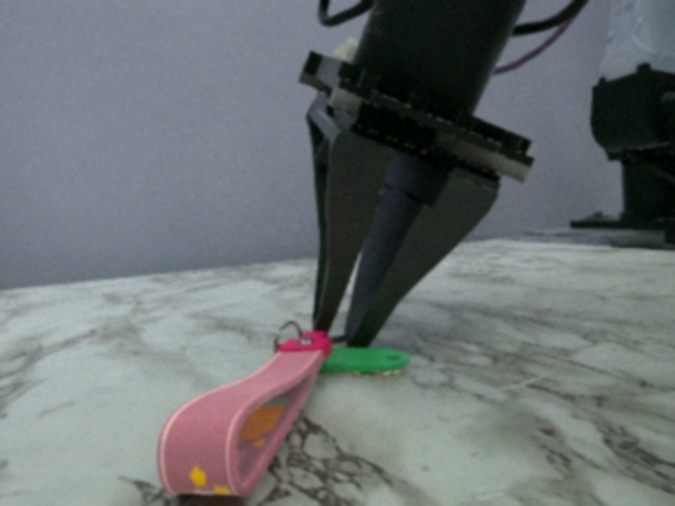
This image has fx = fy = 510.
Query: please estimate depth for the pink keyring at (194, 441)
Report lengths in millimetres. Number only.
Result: 105
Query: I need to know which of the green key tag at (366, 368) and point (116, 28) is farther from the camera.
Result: point (116, 28)
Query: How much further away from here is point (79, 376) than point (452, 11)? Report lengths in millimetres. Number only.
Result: 30
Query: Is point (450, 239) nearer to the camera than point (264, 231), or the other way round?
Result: point (450, 239)
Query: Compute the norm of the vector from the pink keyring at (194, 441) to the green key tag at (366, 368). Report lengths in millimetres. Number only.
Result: 86
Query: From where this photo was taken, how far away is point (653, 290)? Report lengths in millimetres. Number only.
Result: 296
